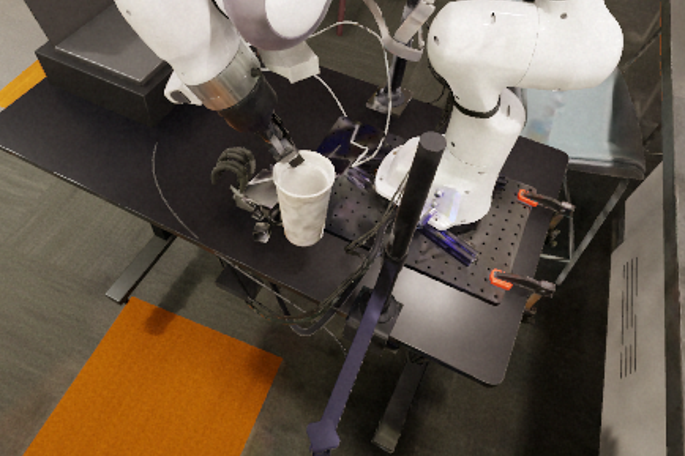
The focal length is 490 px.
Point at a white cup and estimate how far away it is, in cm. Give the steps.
Location: (302, 185)
Opposite edges: (303, 150), (303, 245)
Size in pixels = 245 - 150 = 95 px
Real size ~ 15.8 cm
Distance from the camera = focal length * real size / size in pixels = 490 * 15.8 / 95 = 81.5 cm
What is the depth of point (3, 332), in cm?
172.7
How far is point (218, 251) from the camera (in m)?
0.937
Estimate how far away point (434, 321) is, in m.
0.869
